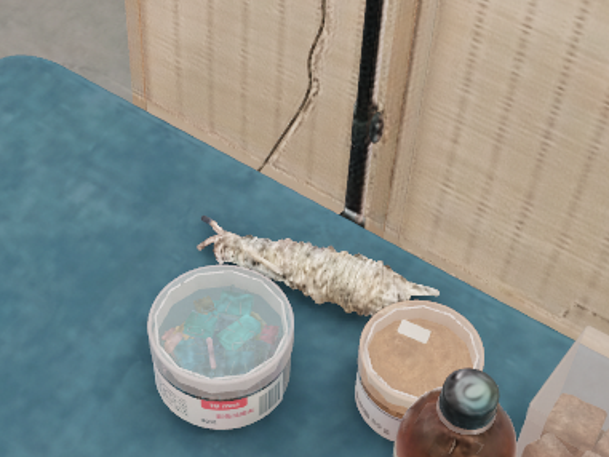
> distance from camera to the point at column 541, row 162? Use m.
1.42
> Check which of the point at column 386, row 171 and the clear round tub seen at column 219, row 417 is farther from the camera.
point at column 386, row 171
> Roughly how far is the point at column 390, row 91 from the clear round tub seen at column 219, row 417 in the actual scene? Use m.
0.85
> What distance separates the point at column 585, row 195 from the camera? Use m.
1.41
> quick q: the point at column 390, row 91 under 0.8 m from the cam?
nope
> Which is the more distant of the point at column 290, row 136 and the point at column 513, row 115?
point at column 290, row 136
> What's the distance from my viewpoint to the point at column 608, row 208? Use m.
1.40
